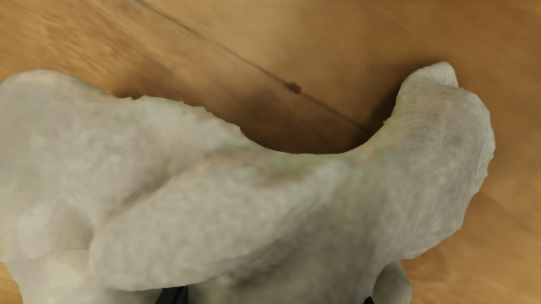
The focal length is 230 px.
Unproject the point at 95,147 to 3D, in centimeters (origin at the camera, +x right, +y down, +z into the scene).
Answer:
(-5.0, -0.1, 6.5)

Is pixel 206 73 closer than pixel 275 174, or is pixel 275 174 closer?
pixel 275 174

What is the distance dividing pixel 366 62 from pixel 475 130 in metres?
0.05

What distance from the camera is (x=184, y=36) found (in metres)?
0.10

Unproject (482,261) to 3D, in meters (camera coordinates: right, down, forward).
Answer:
(0.126, 0.065, 0.136)

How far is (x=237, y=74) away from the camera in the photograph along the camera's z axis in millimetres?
109

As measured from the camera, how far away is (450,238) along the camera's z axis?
132 mm

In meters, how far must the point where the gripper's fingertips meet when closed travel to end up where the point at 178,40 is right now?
0.11

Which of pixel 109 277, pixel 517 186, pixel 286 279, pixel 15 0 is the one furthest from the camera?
pixel 517 186

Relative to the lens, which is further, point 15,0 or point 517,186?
point 517,186

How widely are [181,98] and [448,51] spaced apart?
0.13 metres

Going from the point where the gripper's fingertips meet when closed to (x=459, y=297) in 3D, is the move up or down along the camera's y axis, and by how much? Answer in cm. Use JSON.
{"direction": "down", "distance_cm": 3.9}

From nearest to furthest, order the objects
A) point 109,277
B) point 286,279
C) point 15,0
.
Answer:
point 109,277
point 286,279
point 15,0

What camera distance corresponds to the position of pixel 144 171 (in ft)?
0.22

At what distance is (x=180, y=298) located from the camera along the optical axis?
0.08m

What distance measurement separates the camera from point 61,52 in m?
0.11

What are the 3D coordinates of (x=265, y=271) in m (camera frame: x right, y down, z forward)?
(-0.002, 0.042, 0.081)

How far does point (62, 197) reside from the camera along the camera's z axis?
0.07 m

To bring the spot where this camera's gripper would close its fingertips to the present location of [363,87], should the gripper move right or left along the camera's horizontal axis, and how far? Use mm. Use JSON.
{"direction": "right", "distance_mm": 46}

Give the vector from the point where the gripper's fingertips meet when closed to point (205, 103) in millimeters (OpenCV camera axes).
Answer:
(-30, -76, 11)

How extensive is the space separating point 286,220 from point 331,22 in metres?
0.09

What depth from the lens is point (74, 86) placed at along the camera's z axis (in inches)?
2.74

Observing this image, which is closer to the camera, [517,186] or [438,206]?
[438,206]

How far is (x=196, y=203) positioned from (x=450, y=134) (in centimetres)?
7.5

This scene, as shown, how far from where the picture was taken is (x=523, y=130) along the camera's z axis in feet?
0.38

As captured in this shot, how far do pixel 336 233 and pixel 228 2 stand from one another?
0.10m

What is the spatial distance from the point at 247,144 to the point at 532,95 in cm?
14.2
